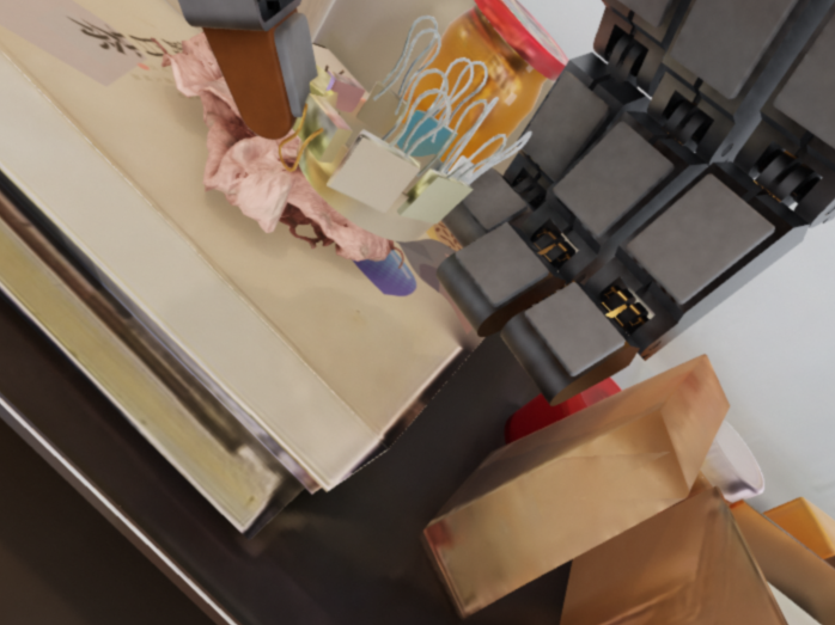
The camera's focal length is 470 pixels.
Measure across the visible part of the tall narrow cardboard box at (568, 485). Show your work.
Real size ≈ 18.0 cm
Edges: (435, 558), (727, 399)
Size in pixels = √((727 − 435)² + (558 − 399)²) = 332 px
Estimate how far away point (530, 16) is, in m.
0.323
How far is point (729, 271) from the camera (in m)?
0.137
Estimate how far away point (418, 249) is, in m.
0.319
